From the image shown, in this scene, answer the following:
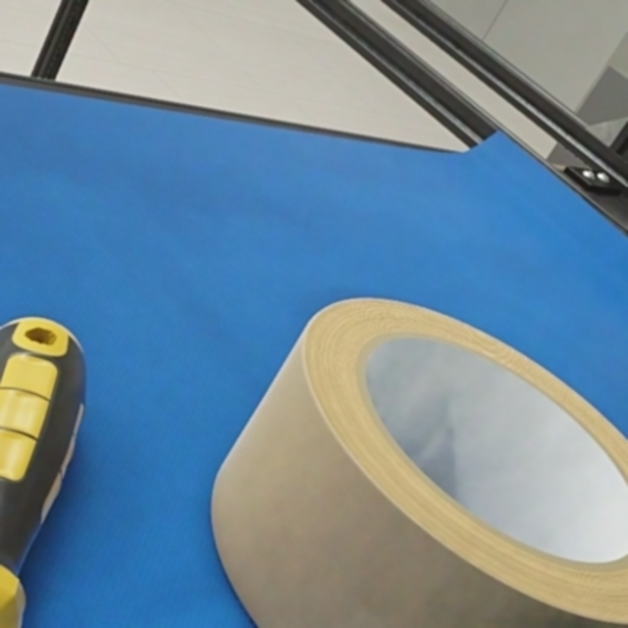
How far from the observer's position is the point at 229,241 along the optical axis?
405 millimetres

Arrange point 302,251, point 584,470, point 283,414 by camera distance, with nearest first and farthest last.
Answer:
point 283,414
point 584,470
point 302,251

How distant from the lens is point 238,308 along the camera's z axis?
36.8 centimetres

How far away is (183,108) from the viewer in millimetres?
496

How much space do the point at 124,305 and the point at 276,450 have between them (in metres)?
0.10

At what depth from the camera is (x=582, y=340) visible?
0.50 metres

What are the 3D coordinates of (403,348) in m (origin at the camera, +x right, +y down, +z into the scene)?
(0.024, 0.009, 0.293)

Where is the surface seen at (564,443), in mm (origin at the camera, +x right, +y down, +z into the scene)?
(68, 35, 302)

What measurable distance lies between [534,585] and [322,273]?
0.704 ft

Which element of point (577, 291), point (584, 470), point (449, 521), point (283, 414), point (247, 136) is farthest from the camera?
point (577, 291)

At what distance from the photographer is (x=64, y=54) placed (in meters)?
1.22

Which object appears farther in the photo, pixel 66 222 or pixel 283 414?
pixel 66 222

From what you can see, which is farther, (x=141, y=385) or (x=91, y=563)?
(x=141, y=385)

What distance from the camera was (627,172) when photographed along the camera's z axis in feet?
2.56

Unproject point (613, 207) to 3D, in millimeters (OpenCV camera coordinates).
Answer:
(200, -71, 741)

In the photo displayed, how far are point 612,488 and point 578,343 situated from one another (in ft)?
0.71

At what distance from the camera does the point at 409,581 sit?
0.743ft

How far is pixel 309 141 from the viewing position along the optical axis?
540mm

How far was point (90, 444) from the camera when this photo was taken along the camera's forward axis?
0.898 feet

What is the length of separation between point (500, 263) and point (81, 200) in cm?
23.2

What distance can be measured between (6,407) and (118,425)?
5.8 cm

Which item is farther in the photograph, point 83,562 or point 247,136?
point 247,136

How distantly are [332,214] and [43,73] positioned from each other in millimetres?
837
